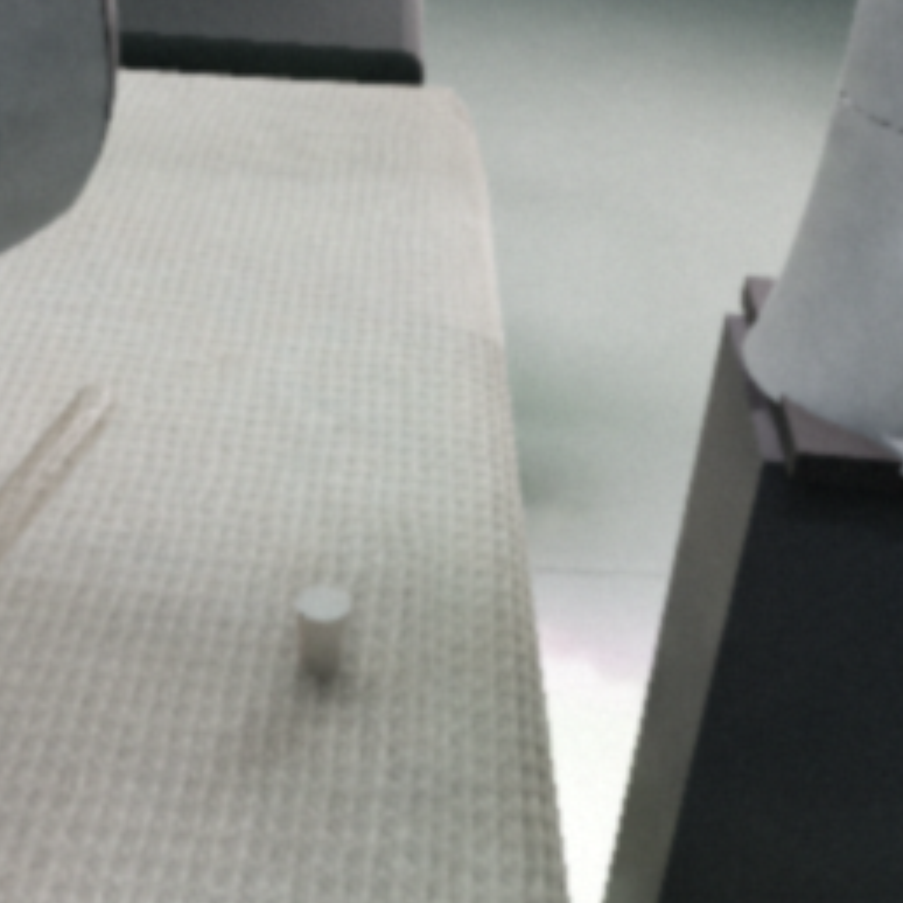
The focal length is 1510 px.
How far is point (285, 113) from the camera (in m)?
0.991
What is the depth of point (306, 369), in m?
0.721
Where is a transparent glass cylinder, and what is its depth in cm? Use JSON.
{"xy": [15, 505], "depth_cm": 58.1}
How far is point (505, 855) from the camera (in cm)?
48.1
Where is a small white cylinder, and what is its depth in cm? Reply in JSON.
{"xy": [327, 607], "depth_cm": 53.1}
